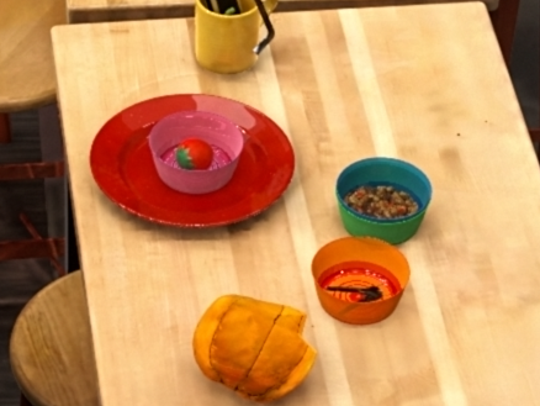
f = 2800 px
The plush pumpkin at pixel x=243, y=359 and the orange bowl at pixel x=360, y=272 sit about 0.30 m from each other.
Depth comparison of point x=482, y=257 and point x=63, y=9: the farther is point x=63, y=9.
From the lens, the plush pumpkin at pixel x=243, y=359 is about 3.16 m away.
The orange bowl at pixel x=360, y=272 is at a depth of 3.41 m.
Comparing point x=525, y=389 and point x=64, y=278, the smaller distance from the camera belongs to point x=525, y=389.
Point x=257, y=217 sits 3.48 m from the camera.
Measured point to point, point x=227, y=38 and point x=257, y=217 are 0.29 m apart.
Point x=227, y=38 sits 3.65 m from the camera.
